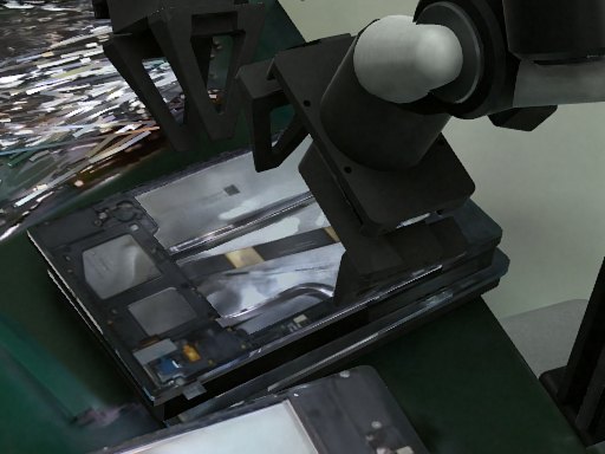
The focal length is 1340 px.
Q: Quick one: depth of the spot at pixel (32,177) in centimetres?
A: Approximately 88.8cm.
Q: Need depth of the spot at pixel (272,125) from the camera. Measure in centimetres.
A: 94.7cm.
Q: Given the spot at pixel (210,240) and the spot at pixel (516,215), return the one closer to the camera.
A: Closer: the spot at pixel (210,240)
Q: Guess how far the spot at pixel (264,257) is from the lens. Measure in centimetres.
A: The camera is 79.3cm from the spot at pixel (264,257).
